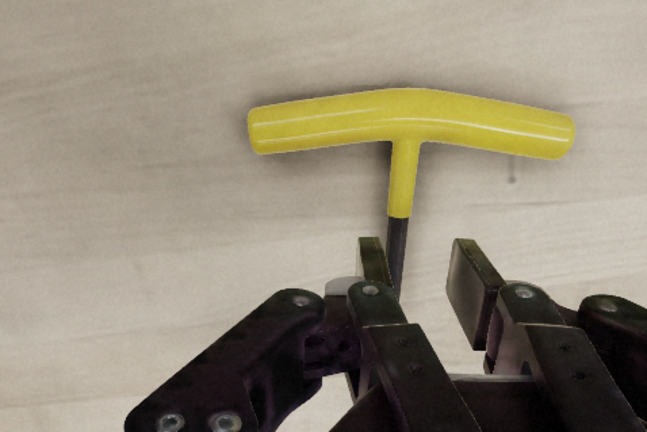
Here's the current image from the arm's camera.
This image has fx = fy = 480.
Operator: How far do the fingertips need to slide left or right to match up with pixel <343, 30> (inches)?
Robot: It comes to 1.0 in to the left.
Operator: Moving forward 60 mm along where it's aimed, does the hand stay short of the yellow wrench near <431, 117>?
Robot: No
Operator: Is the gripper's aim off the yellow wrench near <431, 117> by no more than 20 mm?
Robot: No
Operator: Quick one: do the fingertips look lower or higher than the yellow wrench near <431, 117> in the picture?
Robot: In the picture, the fingertips appear lower than the yellow wrench near <431, 117>.
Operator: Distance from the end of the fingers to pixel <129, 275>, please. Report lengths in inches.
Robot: I estimate 5.7 in.
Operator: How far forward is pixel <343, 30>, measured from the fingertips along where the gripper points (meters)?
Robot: Still 0.058 m.
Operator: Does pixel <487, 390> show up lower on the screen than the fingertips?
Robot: Yes.
